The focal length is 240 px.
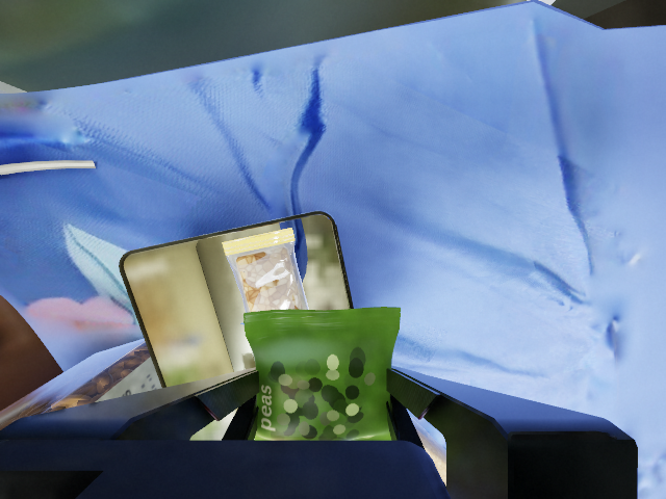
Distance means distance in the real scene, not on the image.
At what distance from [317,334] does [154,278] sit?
12.8cm

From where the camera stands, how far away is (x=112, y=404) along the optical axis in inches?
1.95

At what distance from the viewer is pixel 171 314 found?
16.6 cm

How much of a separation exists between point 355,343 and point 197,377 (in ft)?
0.49

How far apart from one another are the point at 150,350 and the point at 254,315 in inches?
3.86

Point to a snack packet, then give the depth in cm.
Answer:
(263, 290), 20.2 cm

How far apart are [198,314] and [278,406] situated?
0.13 m

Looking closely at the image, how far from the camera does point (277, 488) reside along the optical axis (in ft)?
0.10

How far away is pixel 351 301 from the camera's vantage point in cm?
14.2

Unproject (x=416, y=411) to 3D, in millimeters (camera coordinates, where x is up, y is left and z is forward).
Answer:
(-46, -24, 67)

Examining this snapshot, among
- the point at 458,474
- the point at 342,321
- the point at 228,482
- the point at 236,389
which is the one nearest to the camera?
the point at 228,482

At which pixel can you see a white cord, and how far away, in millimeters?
[59, 163], 187 millimeters

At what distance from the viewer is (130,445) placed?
0.116ft

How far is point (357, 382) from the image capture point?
9.3cm

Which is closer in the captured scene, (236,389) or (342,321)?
(236,389)

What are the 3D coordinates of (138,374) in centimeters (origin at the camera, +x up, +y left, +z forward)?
(-9.9, 15.4, 18.9)

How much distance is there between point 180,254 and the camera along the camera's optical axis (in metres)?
0.19

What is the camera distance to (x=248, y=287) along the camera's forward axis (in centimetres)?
20.1

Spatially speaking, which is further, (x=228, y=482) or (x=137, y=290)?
(x=137, y=290)
